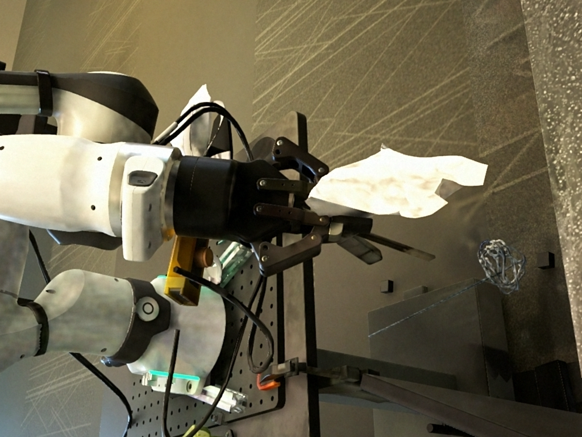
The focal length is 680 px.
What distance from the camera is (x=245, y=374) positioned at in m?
0.963

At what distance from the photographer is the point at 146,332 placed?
3.041 ft

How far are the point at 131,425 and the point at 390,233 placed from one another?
0.951 metres

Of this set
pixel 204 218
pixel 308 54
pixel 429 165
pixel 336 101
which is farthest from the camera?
pixel 308 54

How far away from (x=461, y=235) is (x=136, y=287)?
99.1 cm

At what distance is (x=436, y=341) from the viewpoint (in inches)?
60.46

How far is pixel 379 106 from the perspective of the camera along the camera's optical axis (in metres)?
2.103

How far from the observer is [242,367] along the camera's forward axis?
3.192ft

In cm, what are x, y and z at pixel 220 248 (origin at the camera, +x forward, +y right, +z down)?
(111.7, -11.6, 5.0)

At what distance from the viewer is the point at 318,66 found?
2.445 meters

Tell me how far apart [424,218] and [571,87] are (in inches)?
51.66

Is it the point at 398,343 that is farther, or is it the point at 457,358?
the point at 398,343

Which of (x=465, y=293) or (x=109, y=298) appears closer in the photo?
(x=109, y=298)

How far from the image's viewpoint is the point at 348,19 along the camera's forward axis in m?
2.367

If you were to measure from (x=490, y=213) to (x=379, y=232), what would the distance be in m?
0.380

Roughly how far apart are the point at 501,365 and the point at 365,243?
58.4 cm

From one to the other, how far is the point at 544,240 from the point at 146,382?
935 millimetres

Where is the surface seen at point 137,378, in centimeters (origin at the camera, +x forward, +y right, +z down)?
(124.5, -28.1, 29.1)

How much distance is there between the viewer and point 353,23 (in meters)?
2.337

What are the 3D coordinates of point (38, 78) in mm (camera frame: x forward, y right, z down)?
(665, -246, -136)

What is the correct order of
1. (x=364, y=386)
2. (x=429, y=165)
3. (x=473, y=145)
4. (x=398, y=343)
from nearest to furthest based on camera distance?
(x=429, y=165) → (x=364, y=386) → (x=398, y=343) → (x=473, y=145)

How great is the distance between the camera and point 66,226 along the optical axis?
610 mm

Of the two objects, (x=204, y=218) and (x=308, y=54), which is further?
(x=308, y=54)
